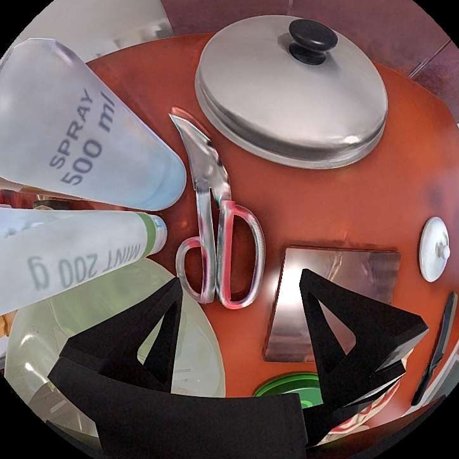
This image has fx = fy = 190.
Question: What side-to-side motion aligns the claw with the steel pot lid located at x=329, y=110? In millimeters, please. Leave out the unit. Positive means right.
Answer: 85

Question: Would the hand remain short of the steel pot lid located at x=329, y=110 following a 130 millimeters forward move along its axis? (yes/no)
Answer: no

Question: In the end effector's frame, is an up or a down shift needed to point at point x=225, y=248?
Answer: down

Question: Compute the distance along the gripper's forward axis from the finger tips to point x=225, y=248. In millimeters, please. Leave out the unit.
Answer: 56

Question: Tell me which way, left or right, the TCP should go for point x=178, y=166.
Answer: left

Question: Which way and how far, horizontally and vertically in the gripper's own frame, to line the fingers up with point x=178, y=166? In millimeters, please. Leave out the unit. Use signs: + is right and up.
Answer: (-52, 56)

